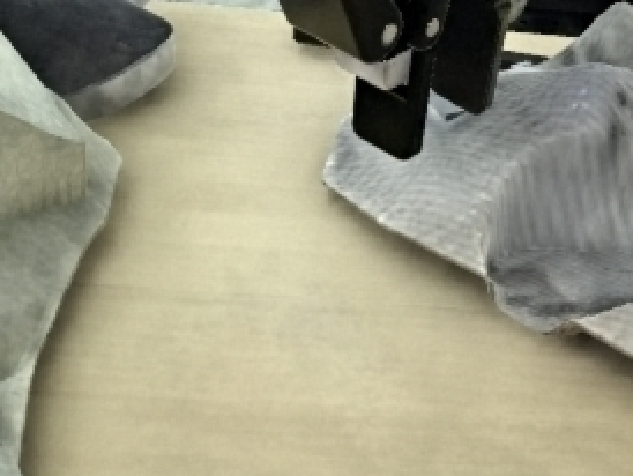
Which of pixel (174, 246) and pixel (33, 326) is at the greater distance from the camera?
Pixel (174, 246) lies farther out.
How far does the camera sit from pixel (114, 3)? (in cm)
I'd estimate 35.6 cm.
Straight-line distance, pixel (416, 320) to pixel (130, 234)? (in cm)
About 10.1 cm.
Tell me how far into the scene pixel (544, 95) sits, measured from the camera. (in cm)
The depth is 30.1 cm.
Tell me how far into the scene pixel (130, 234) sits, measured from the camera. (in cm)
Pixel (130, 234) sits about 31.4 cm away.
From this vantage point, how far off is pixel (135, 213)? (in cm)
I'd estimate 32.2 cm.
what depth is pixel (416, 320) at
(in cm)
Pixel (416, 320) sits about 29.0 cm away.
